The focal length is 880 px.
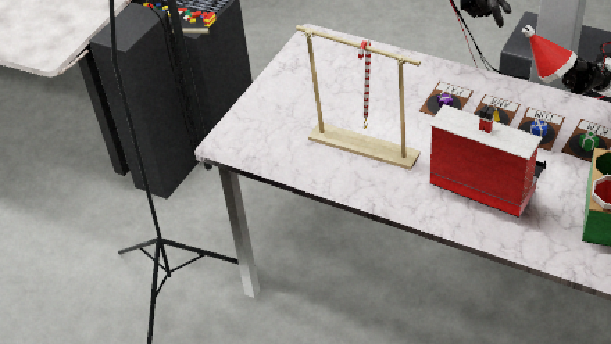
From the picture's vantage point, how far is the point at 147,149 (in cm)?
330.2

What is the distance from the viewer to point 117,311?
123.83 inches

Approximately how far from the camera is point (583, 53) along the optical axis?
293.6cm

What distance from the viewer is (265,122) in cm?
268.0

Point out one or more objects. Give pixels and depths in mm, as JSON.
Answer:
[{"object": "red box", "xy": [482, 172], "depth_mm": 2298}, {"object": "white lid", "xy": [486, 131], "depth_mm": 2238}, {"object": "wooden rack", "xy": [347, 142], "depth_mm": 2569}]

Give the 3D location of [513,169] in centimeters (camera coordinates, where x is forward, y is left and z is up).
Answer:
(222.8, -53.3, 0.5)

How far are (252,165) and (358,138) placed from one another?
32.5cm

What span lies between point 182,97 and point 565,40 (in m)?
1.449

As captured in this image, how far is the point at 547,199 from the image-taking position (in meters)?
2.374

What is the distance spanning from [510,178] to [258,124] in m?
0.812

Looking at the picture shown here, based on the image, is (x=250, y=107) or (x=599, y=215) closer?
(x=599, y=215)

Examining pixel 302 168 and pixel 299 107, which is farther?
pixel 299 107

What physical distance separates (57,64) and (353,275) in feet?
4.140

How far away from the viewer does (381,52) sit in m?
2.297

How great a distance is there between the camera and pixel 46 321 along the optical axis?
3141 mm

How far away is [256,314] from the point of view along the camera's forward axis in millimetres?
3087

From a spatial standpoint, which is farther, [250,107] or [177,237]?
[177,237]

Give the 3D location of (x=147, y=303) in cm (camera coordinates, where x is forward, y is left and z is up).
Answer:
(316.0, 56.4, -47.0)
